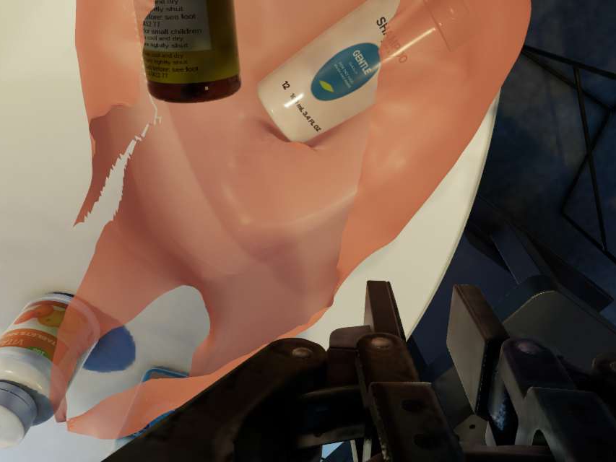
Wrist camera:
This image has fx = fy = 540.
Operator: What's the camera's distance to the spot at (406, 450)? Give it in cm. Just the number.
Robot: 8.2
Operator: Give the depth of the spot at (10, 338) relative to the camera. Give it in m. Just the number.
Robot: 0.341
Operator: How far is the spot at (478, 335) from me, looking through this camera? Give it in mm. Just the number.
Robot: 136
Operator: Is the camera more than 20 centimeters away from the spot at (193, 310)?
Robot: yes
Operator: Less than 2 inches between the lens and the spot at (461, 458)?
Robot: no
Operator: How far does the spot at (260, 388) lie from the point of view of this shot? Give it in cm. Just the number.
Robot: 10.4
